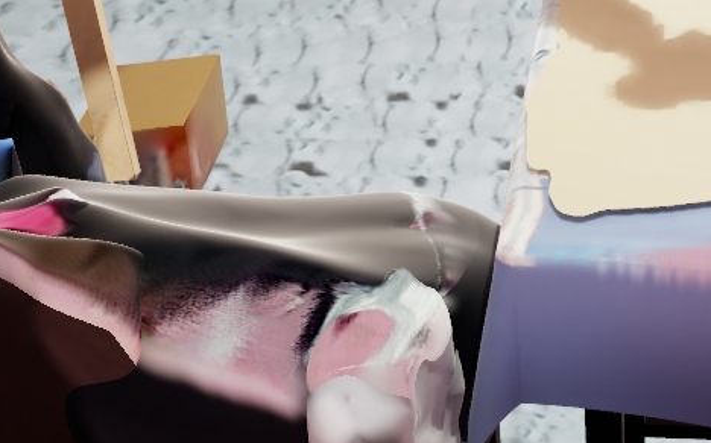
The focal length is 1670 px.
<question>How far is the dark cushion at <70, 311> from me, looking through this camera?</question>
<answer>130 centimeters.</answer>
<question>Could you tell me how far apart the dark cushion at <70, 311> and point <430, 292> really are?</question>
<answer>29 centimeters.</answer>
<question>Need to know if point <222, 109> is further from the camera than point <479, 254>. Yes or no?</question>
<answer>Yes.</answer>
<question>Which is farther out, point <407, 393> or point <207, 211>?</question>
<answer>Point <207, 211>.</answer>
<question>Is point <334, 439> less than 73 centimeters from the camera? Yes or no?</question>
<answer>No.</answer>
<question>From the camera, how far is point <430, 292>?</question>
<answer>134 centimeters.</answer>
